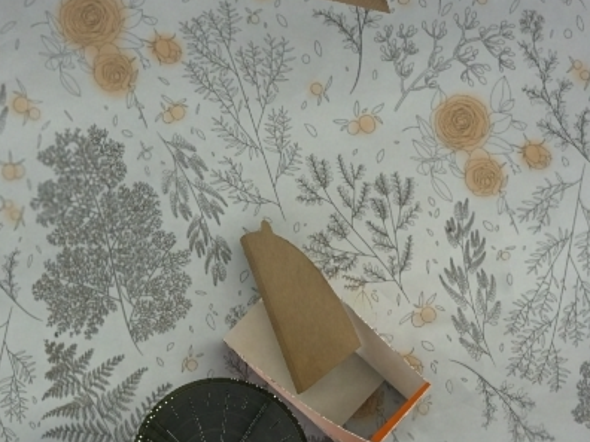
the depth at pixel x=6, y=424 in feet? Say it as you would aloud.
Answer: five feet
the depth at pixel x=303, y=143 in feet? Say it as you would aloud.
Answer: six feet
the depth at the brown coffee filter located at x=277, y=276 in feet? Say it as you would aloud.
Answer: five feet
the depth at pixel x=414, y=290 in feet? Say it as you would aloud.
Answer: five feet
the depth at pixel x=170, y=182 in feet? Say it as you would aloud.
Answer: five feet
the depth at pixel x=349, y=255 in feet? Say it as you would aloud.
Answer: five feet
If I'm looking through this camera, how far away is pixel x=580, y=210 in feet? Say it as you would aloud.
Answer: six feet
